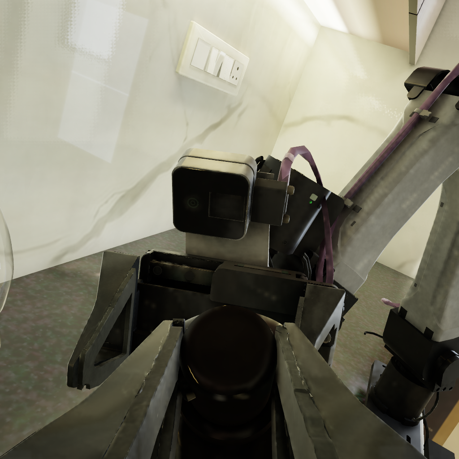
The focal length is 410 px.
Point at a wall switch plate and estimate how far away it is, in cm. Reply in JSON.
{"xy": [215, 56], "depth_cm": 76.8}
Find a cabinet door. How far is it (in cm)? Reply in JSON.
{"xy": [418, 32], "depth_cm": 88.4}
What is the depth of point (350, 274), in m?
0.347
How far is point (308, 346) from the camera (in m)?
0.083
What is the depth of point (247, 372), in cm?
8.5
